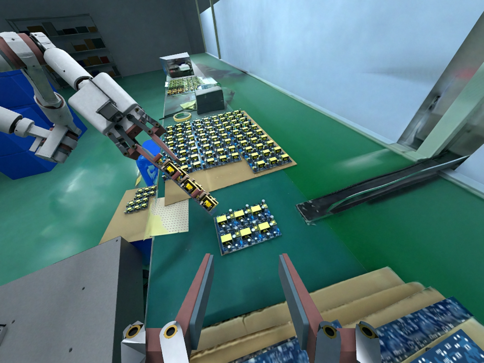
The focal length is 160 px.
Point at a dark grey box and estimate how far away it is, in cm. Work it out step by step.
Pixel: (206, 101)
Edge pixels: (196, 102), (223, 97)
Span in pixels = √((223 - 196)² + (102 - 97)²) = 27 px
Actual span ≈ 15.0 cm
Depth = focal length · actual span / span in pixels = 160 · 15.0 / 27 = 88.9 cm
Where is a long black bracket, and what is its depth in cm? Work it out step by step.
Pixel: (391, 181)
Edge pixels: (382, 174), (388, 192)
Span in pixels = √((388 - 382)² + (192 - 174)²) = 19 px
Actual span ≈ 4.8 cm
Depth = focal length · actual span / span in pixels = 160 · 4.8 / 19 = 40.4 cm
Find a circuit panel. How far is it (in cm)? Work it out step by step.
Pixel: (248, 235)
Edge pixels: (217, 235), (273, 216)
Span in pixels = √((273 - 217)² + (235 - 216)²) = 59 px
Actual span ≈ 13.4 cm
Depth = focal length · actual span / span in pixels = 160 · 13.4 / 59 = 36.3 cm
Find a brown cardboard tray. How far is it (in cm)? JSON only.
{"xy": [241, 168], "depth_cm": 51.8}
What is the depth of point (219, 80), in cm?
143.4
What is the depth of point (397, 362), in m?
0.15
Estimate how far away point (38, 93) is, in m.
0.38
